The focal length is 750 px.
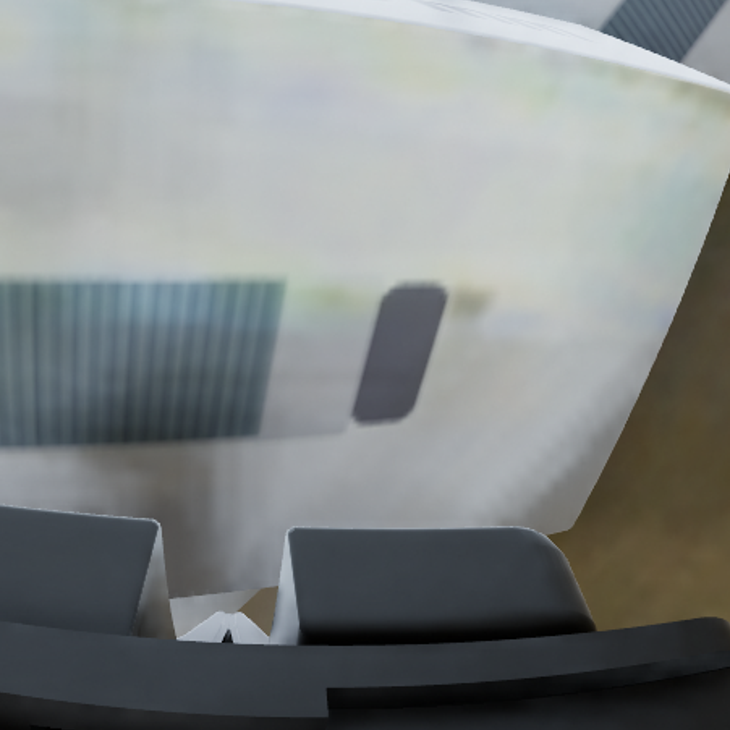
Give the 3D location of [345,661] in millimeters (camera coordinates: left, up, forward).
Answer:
(1, -17, 40)

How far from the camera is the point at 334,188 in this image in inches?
2.72

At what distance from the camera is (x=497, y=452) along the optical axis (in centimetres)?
10.3

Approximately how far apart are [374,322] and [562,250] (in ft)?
0.080

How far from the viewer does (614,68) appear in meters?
0.074

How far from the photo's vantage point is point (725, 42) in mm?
128

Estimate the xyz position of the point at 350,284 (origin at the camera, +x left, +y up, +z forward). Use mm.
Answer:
(1, 8, 76)

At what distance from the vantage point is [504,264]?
0.083m

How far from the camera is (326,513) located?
0.096 metres

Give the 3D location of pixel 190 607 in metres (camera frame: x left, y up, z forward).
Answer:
(0.038, -0.056, 0.162)

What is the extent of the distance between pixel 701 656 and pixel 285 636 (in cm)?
2.8

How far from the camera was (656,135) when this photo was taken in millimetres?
81

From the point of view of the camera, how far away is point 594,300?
93 millimetres

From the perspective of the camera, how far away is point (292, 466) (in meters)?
0.089
